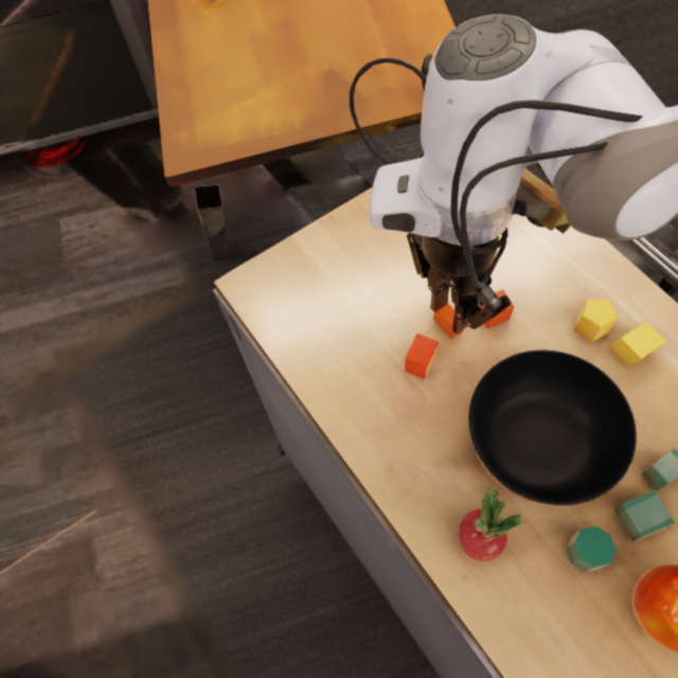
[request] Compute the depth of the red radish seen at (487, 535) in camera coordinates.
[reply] About 619 mm.
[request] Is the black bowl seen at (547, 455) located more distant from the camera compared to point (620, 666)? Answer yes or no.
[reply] Yes.
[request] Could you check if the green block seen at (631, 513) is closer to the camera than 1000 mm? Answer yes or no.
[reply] Yes.
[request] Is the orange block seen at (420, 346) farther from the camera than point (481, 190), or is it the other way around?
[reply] The orange block seen at (420, 346).
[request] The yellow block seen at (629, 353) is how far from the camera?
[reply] About 764 mm.
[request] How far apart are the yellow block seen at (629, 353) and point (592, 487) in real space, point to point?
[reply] About 173 mm.
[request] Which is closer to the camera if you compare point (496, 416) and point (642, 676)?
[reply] Point (642, 676).
